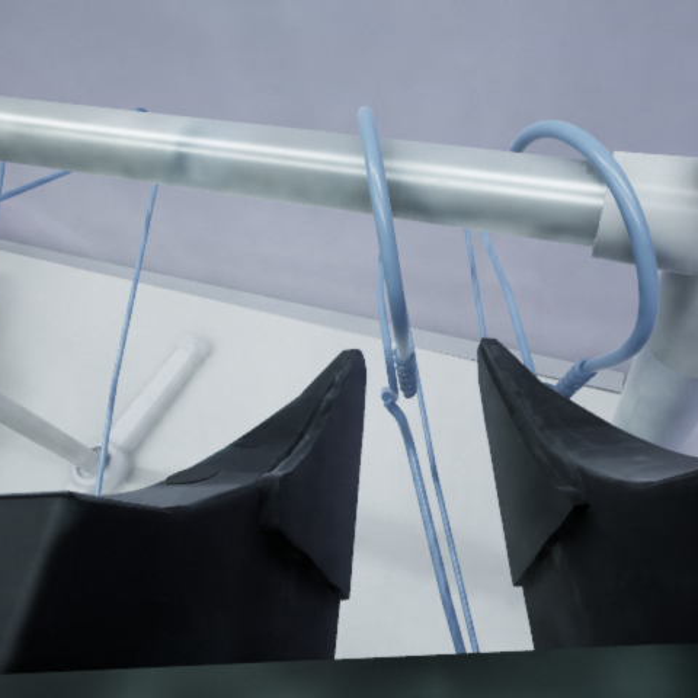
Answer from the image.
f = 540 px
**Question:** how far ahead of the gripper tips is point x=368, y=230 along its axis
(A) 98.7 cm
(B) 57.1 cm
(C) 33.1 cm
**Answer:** (C) 33.1 cm

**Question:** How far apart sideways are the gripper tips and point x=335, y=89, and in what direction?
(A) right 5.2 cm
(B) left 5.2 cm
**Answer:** (B) left 5.2 cm

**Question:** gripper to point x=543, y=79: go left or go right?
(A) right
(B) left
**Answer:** (A) right

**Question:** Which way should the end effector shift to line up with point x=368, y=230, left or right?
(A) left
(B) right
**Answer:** (A) left

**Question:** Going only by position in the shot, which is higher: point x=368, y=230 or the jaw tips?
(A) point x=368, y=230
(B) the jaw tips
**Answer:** (A) point x=368, y=230

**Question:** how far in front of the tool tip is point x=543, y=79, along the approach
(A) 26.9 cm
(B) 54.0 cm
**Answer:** (A) 26.9 cm

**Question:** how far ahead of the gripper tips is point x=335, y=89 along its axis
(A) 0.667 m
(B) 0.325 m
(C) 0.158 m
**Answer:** (B) 0.325 m

